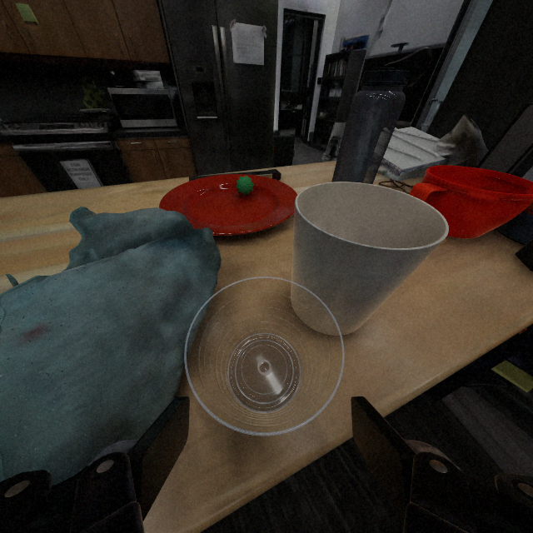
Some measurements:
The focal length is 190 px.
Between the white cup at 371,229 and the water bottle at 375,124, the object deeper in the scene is the water bottle.
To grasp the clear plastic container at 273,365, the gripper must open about 3.7in.
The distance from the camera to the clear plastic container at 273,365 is 6.4in.
